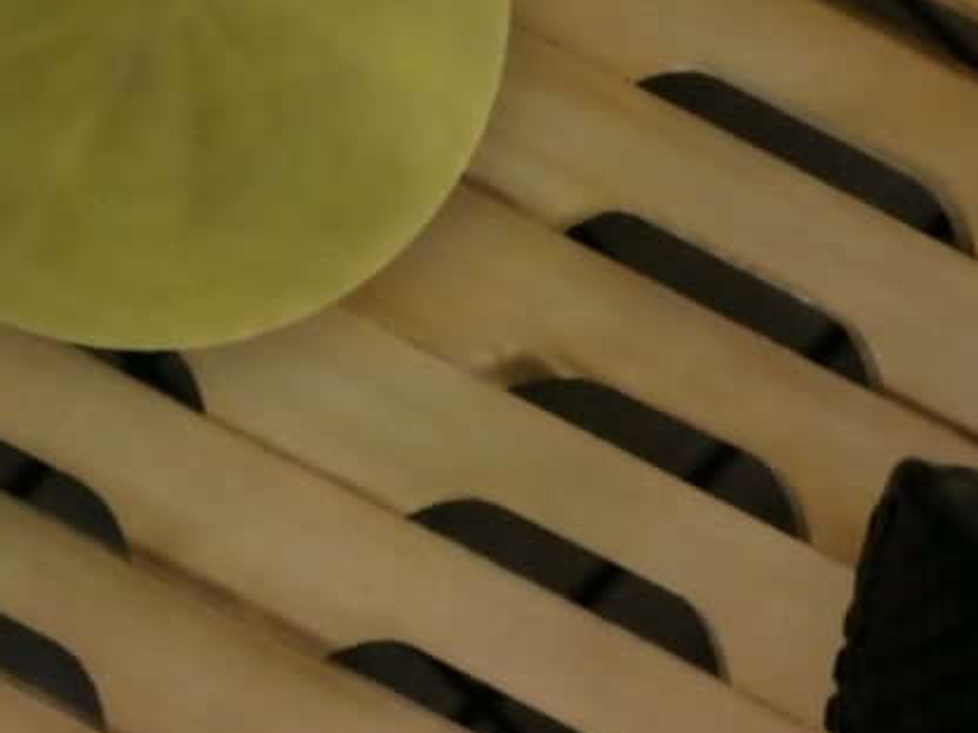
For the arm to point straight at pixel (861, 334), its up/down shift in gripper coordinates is 0.017m down.
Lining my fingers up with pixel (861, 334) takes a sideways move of 0.053m right.
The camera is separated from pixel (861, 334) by 0.177m.
